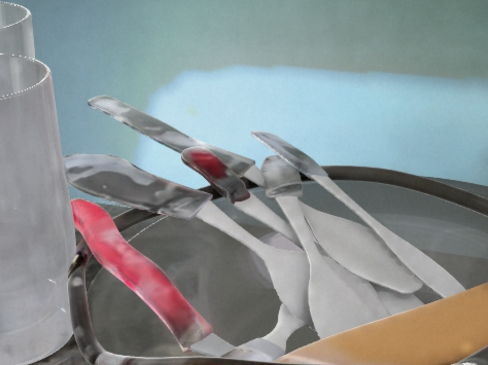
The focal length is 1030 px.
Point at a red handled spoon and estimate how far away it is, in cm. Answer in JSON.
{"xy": [102, 242], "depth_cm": 41.9}
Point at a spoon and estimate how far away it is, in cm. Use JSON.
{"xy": [328, 307], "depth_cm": 41.9}
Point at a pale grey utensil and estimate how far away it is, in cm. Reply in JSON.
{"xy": [433, 282], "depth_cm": 44.0}
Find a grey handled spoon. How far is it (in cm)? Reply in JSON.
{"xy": [150, 196], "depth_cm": 46.1}
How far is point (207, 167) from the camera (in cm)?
47.1
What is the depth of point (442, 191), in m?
0.470
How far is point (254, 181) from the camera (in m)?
0.476
